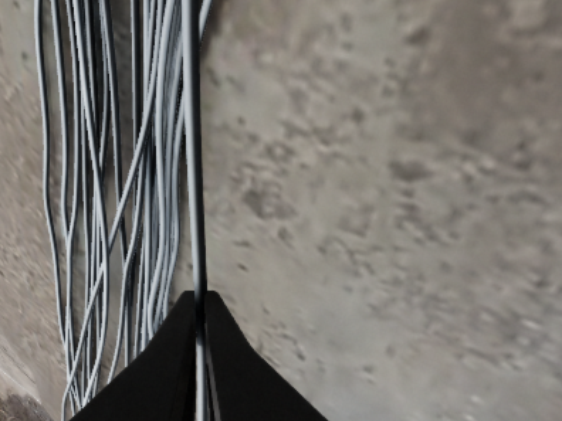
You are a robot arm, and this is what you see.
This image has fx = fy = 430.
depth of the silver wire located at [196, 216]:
3.7in.
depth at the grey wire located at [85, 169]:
8.6in.
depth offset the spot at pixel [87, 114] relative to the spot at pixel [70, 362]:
-5.5in.
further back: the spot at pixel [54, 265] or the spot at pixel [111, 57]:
The spot at pixel [54, 265].
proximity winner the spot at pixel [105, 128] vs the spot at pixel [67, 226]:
The spot at pixel [105, 128].
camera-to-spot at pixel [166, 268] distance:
8.7in.
